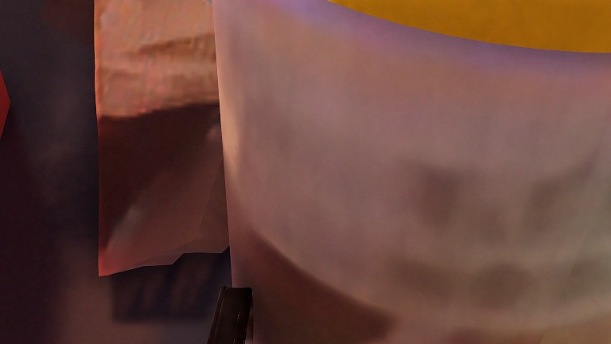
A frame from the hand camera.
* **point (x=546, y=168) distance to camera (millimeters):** 93
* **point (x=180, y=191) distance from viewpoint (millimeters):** 213
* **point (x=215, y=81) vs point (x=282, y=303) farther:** point (x=215, y=81)
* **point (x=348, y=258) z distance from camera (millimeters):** 116
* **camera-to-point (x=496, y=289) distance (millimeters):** 111
